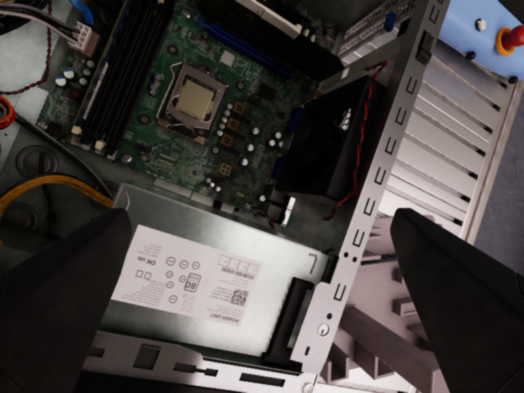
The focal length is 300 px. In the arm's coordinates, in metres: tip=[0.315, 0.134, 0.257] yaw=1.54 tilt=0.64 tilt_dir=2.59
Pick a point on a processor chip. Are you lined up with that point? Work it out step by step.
Processor chip: pixel (196, 101)
Spot straight below the gripper: (185, 189)
Error right in the picture ~ 0.010 m
Error up in the picture ~ 0.088 m
Picture right, in the arm's axes = (cos(yaw), sin(yaw)) = (cos(1.54), sin(1.54)) = (0.031, 1.000)
Picture up, in the arm's axes = (-sin(yaw), cos(yaw)) = (-1.000, 0.031)
Move = error right * picture right + error up * picture up = 0.010 * (0.031, 1.000) + 0.088 * (-1.000, 0.031) = (-0.088, 0.013) m
New position = tip + move = (0.315, 0.134) + (-0.088, 0.013) = (0.227, 0.147) m
Length of the move = sqrt((-0.088)**2 + 0.013**2) = 0.089 m
Lined up (within 0.02 m)? 0.089 >= 0.02, so no
